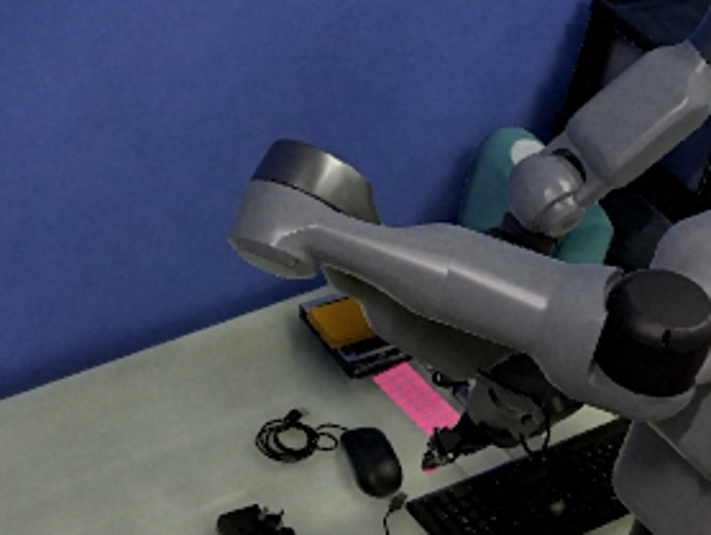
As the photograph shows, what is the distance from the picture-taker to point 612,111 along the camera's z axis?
179.6cm

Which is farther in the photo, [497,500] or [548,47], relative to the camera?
[548,47]

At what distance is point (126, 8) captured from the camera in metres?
1.680

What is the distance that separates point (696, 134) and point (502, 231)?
0.378 metres

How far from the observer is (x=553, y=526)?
186.3cm

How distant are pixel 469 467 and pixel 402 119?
0.488m

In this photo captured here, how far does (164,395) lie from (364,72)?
491 millimetres

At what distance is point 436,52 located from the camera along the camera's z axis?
6.698 ft

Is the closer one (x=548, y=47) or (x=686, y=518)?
(x=686, y=518)

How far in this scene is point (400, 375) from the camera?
2060mm

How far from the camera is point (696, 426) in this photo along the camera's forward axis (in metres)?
1.397

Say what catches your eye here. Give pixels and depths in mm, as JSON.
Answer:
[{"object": "black computer mouse", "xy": [367, 464], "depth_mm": 1884}, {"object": "power strip cord", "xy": [272, 528], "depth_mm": 1761}, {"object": "black keyboard", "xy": [569, 482], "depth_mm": 1936}]

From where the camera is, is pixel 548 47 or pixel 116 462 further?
pixel 548 47

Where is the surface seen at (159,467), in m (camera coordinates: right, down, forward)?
(-0.241, 0.247, 1.872)

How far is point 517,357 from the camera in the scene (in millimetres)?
1560

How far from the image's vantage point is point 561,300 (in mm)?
1302

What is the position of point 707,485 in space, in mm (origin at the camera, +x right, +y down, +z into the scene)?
(350, 216, 1475)

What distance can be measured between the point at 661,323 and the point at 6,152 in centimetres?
79.2
